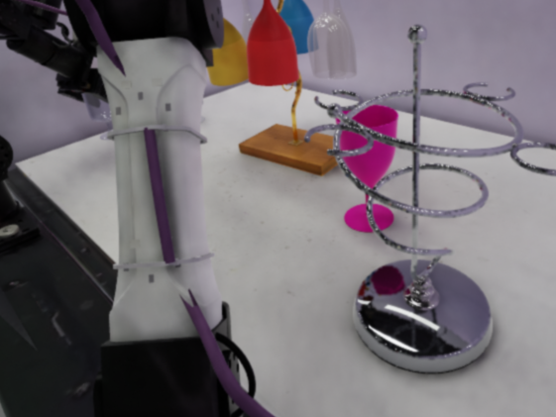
(1) is the camera less than 58 inches away from the red wine glass at (265, 61)
Write 1 for yes and 0 for no.
Solution: 1
(2) At what distance from the camera does the silver round-based rack at (440, 328) appear? Report lengths in inches. Use a full sentence.
Solution: Relative to the camera, the silver round-based rack at (440, 328) sits at a depth of 16.5 inches.
(3) What is the direct line distance between the clear wine glass at (331, 45) and the silver round-based rack at (440, 328)? Report lengths in inches. Use a full sentence.
Solution: The direct distance between the clear wine glass at (331, 45) and the silver round-based rack at (440, 328) works out to 17.8 inches.
(4) For the wine glass rack at (278, 137) and the clear wine glass at (331, 45), which is farther from the camera? Use a full sentence.
Solution: Of the wine glass rack at (278, 137) and the clear wine glass at (331, 45), the more distant from the viewpoint is the wine glass rack.
(5) Does the spot at (505, 375) or the spot at (321, 116) sit farther from the camera? Use a full sentence.
Solution: Between the spot at (321, 116) and the spot at (505, 375), the one that lies farther from the camera is the spot at (321, 116).
(6) Could you estimate how far the spot at (113, 122) is from the camera? Report lengths in inches. Use a full sentence.
Solution: The spot at (113, 122) lies at roughly 11.3 inches from the camera.
(7) Checking: how far is the spot at (176, 55) from my camera right now? Report lengths in inches. Use a full sentence.
Solution: The estimated depth of the spot at (176, 55) from the camera is 11.0 inches.
(8) In this photo, does the spot at (436, 376) lie less than 7.1 inches from the point the shot was taken from? Write 1 for yes and 0 for no.
Solution: 0
